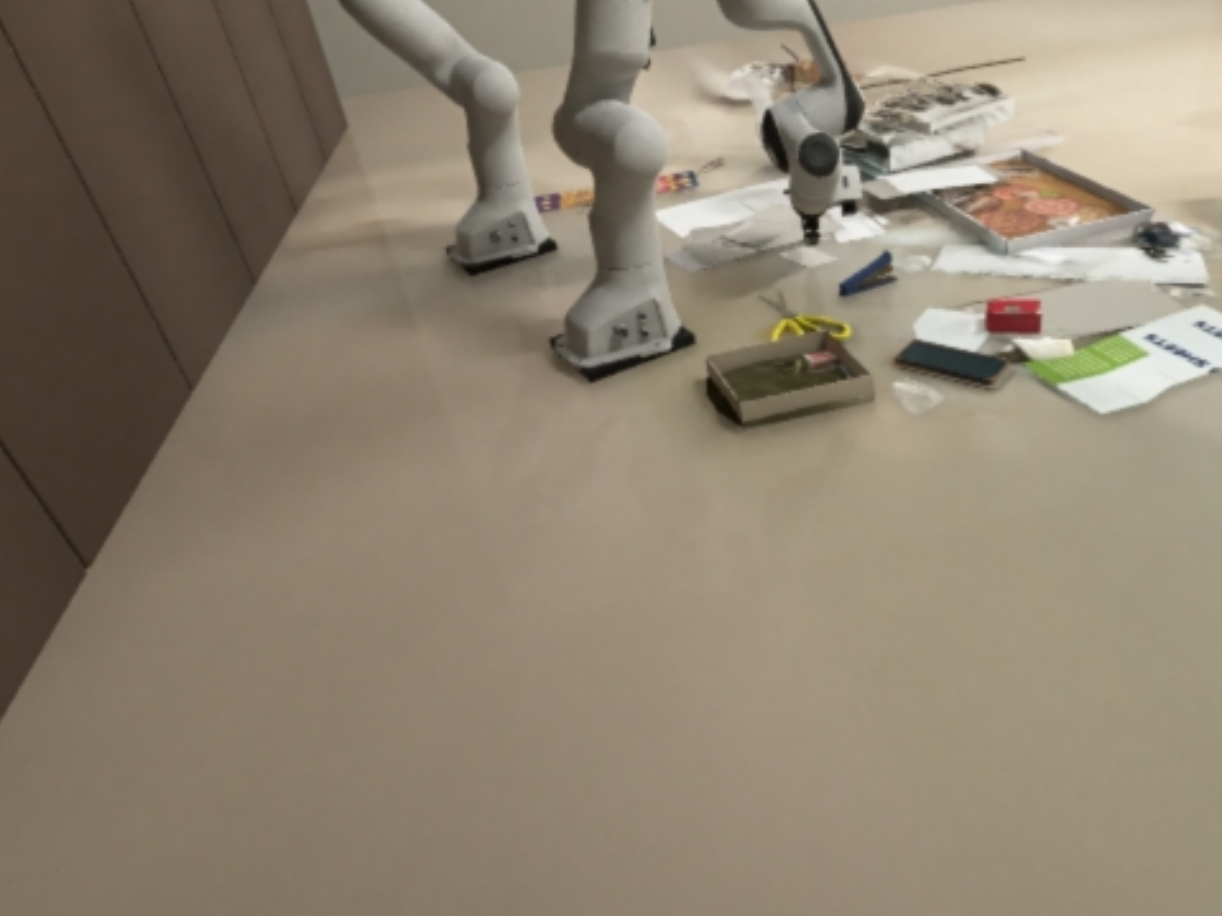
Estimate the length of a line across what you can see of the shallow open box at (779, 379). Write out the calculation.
Actual size ≈ 24.2 cm
Edges: (707, 396), (861, 362)
Size in the image = √((861 - 707)² + (396 - 362)²) = 158 px
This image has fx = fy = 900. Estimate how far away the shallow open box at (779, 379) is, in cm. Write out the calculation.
Distance = focal length · actual size / size in the image = 900 · 24.2 / 158 = 137.8 cm
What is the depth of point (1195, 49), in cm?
285.8
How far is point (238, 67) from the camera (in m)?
2.185
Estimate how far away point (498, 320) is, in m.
1.727
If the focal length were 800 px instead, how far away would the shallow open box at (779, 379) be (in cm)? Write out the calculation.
Distance = focal length · actual size / size in the image = 800 · 24.2 / 158 = 122.5 cm
